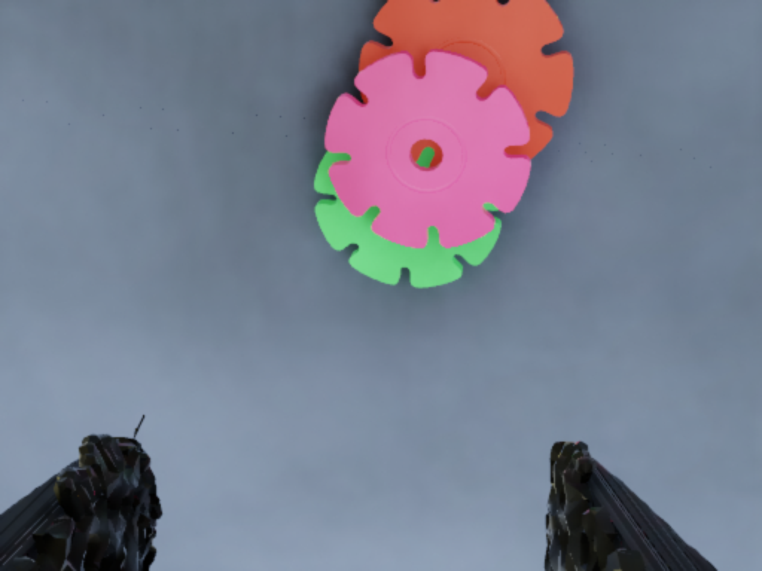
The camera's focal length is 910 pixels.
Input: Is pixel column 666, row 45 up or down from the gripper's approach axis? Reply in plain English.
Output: For pointing at pixel column 666, row 45, the required vertical shift in the gripper frame is up.
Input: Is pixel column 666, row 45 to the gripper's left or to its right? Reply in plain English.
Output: To line up with pixel column 666, row 45, the gripper must shift right.
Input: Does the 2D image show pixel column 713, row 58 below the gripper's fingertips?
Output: No.
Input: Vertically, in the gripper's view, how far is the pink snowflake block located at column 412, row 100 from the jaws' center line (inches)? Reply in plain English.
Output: According to the wrist camera, the pink snowflake block located at column 412, row 100 sits relative to the claw's center line at 0.9 inches up.
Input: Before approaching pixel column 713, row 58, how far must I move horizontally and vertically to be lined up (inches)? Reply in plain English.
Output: The gripper is lined up with pixel column 713, row 58 once it moves 2.1 inches to the right and 1.2 inches up.
